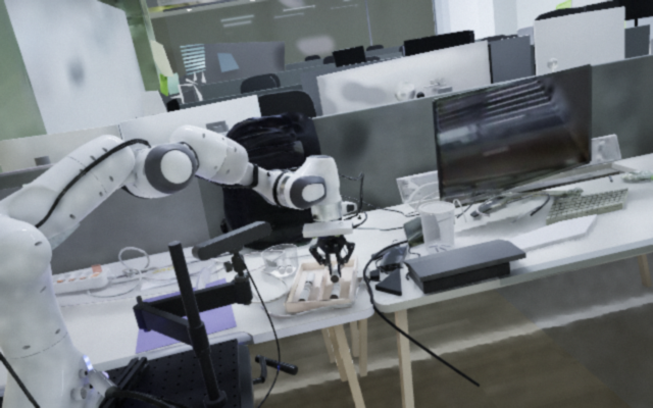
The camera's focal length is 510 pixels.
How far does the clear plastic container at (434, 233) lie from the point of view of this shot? approx. 1.56 metres
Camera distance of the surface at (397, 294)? approx. 1.37 metres
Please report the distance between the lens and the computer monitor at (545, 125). approx. 1.74 metres
